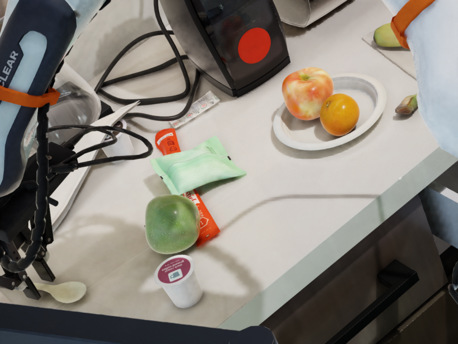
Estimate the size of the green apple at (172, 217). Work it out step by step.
Physical span ≈ 7.1 cm
Edges: (172, 194), (172, 253)
Span in pixels = 253 - 194 = 59 px
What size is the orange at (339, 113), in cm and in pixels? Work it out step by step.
Physical span ≈ 5.2 cm
Edges: (324, 129), (354, 99)
Span in pixels = sqrt((354 - 324)^2 + (129 - 99)^2) = 42 px
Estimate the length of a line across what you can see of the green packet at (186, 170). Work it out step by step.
Physical span ≈ 9.5 cm
Edges: (162, 179), (228, 155)
Span in pixels = sqrt((228 - 162)^2 + (179 - 155)^2) = 70 px
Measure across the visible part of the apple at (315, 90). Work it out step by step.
Physical span ≈ 6.6 cm
Edges: (284, 101), (333, 85)
Span in pixels = sqrt((333 - 284)^2 + (101 - 85)^2) = 52 px
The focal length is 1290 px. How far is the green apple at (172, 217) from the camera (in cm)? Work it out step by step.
Distance = focal length * physical span / span in pixels = 1290 * 7.1 / 59 = 155.2 cm
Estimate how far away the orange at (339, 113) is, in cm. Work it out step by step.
Distance = focal length * physical span / span in pixels = 1290 * 5.2 / 42 = 159.7 cm
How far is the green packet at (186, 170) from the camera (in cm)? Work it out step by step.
Distance = focal length * physical span / span in pixels = 1290 * 9.5 / 70 = 175.1 cm
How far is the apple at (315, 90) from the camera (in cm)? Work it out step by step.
Distance = focal length * physical span / span in pixels = 1290 * 6.6 / 52 = 163.7 cm
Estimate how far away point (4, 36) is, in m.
1.23
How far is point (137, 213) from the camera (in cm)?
166.0
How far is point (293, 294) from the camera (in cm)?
150.2
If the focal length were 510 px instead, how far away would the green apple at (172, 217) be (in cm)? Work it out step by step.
Distance = focal length * physical span / span in pixels = 510 * 7.1 / 59 = 61.4 cm
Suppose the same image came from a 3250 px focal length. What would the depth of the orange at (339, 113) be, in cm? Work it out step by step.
Distance = focal length * physical span / span in pixels = 3250 * 5.2 / 42 = 402.4 cm
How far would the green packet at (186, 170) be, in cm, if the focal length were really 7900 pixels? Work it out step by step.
Distance = focal length * physical span / span in pixels = 7900 * 9.5 / 70 = 1072.1 cm
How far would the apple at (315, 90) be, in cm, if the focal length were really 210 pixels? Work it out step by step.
Distance = focal length * physical span / span in pixels = 210 * 6.6 / 52 = 26.7 cm
